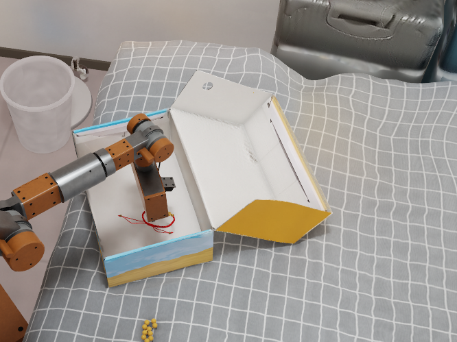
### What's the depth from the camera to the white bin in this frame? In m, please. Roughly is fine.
2.5 metres

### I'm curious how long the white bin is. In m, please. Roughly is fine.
0.3 metres

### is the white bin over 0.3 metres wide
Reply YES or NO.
NO

